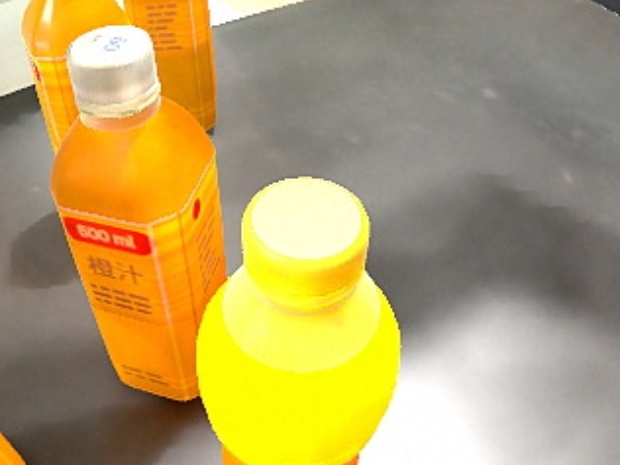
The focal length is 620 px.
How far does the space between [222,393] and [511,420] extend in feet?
0.75

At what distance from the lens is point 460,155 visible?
50.0cm

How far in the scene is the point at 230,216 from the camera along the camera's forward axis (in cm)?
44.2

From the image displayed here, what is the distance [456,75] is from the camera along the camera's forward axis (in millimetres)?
586

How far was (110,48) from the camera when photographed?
0.673 ft

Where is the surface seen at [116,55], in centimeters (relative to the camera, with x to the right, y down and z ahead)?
(-6.6, -6.2, 20.1)

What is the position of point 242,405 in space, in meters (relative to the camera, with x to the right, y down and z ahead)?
(-0.018, 0.048, 0.168)

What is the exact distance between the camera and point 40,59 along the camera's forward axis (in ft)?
1.03

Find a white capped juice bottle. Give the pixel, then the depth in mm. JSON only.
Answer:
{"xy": [152, 244], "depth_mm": 236}

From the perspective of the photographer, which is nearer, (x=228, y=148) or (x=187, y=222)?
(x=187, y=222)

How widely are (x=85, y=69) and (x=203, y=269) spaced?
109mm

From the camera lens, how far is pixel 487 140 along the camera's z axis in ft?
1.69

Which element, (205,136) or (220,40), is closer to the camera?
(205,136)

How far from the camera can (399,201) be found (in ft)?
1.51

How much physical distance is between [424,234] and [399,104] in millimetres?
158

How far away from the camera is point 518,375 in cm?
35.9

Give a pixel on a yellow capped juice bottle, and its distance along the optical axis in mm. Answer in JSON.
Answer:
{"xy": [263, 375], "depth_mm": 162}

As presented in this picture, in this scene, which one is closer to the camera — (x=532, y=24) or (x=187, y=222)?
(x=187, y=222)

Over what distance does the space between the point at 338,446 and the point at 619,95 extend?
55.0cm
